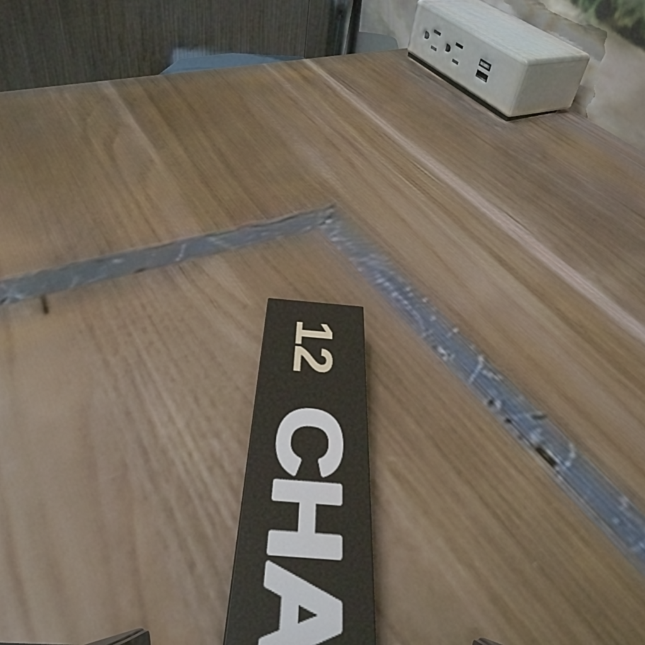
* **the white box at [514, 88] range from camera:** 48 centimetres.
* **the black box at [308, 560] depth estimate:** 20 centimetres.
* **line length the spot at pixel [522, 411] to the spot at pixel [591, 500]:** 5 centimetres.
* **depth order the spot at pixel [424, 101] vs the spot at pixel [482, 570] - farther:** The spot at pixel [424, 101].
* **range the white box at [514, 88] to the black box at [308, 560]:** 41 centimetres.
